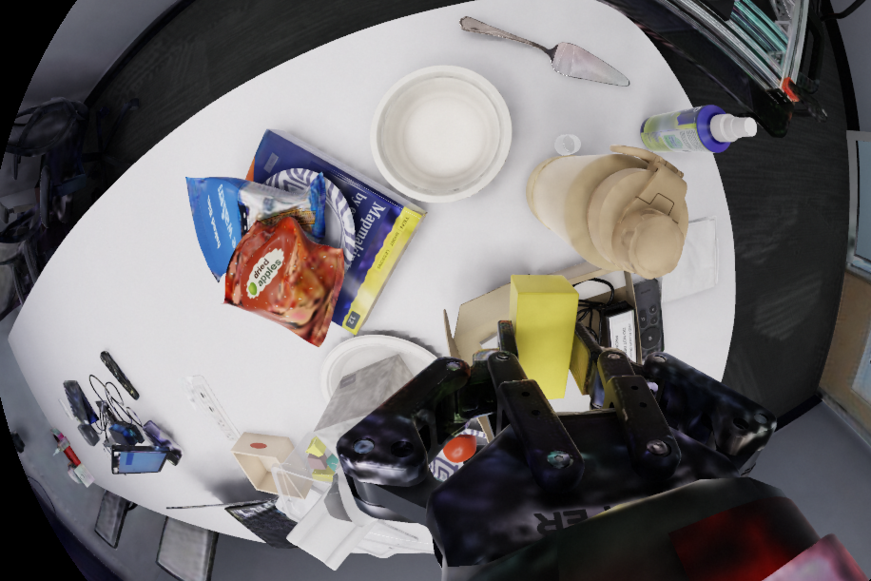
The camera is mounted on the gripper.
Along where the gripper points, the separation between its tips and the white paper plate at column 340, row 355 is 27 cm.
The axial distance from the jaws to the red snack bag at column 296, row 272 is 15 cm.
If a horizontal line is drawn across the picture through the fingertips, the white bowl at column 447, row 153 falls above it.
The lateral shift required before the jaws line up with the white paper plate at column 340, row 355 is 24 cm left.
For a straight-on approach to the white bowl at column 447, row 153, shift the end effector 7 cm left and 12 cm up.
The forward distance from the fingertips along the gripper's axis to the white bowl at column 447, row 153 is 27 cm.
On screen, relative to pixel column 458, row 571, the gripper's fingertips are higher.
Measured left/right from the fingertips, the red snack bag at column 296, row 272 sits 22 cm left.
